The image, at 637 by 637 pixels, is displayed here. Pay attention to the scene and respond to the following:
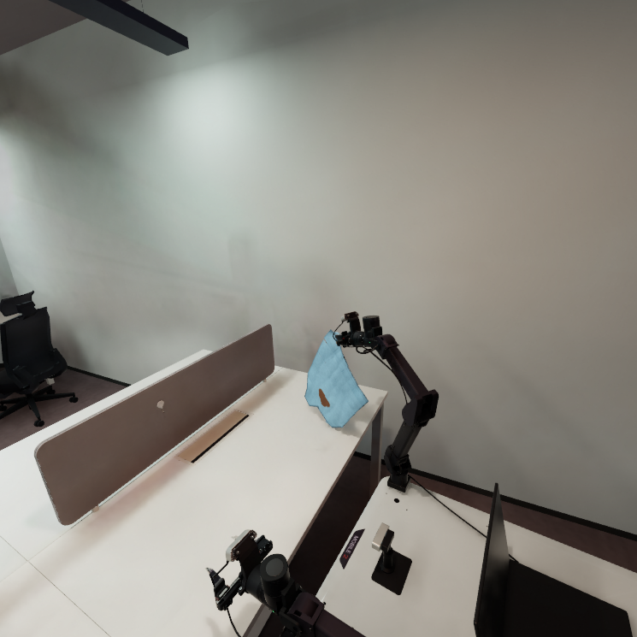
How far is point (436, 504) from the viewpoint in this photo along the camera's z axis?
1142mm

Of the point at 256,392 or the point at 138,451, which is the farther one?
the point at 256,392

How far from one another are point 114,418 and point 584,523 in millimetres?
2463

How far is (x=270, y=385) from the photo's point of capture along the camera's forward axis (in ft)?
6.385

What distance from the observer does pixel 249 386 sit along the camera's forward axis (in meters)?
1.845

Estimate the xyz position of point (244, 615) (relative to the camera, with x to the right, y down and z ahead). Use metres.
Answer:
(-0.191, 0.769, 0.838)

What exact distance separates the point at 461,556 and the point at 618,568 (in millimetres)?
426

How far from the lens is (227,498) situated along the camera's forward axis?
118.3 centimetres

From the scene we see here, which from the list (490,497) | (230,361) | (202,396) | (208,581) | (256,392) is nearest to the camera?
(208,581)

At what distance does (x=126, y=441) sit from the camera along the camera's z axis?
47.87 inches

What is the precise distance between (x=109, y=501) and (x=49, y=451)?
12.98 inches

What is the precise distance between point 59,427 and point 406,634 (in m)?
1.701

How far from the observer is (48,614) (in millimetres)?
847

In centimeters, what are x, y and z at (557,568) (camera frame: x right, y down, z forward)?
(67.2, 71.2, 93.1)

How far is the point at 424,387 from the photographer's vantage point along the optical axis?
3.317 feet

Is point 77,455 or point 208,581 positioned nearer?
point 208,581

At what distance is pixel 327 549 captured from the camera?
5.789 ft

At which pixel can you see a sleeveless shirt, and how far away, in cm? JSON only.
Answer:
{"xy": [333, 392], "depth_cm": 146.1}
